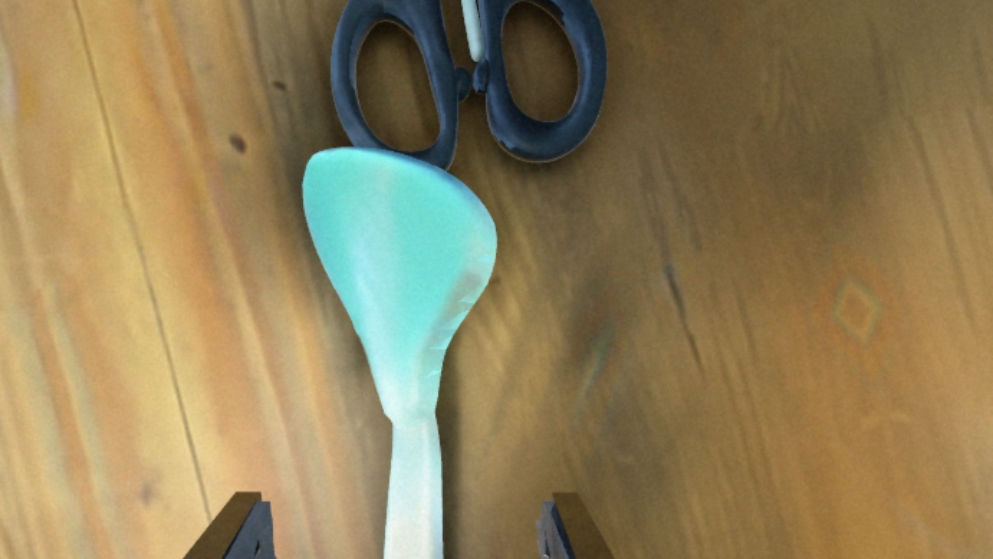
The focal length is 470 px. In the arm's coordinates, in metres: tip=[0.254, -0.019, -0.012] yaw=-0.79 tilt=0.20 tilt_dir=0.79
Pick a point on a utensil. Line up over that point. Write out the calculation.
Utensil: at (431, 236)
Spot straight below the gripper: (415, 472)
Offset right in the picture: about 0.004 m
Offset up in the picture: about 0.055 m
Picture right, in the arm's axes = (cos(yaw), sin(yaw)) = (cos(-0.79), sin(-0.79)) = (0.704, -0.710)
Picture up, in the arm's axes = (-sin(yaw), cos(yaw)) = (0.710, 0.704)
Move = offset right * picture right + offset up * picture up = 0.004 * (0.704, -0.710) + 0.055 * (0.710, 0.704) = (0.042, 0.036) m
Goal = tip + move = (0.254, -0.019) + (0.042, 0.036) = (0.296, 0.017) m
Length of the move = sqrt(0.042^2 + 0.036^2) = 0.055 m
Lined up before the move (within 0.02 m)? 0.055 >= 0.02, so no
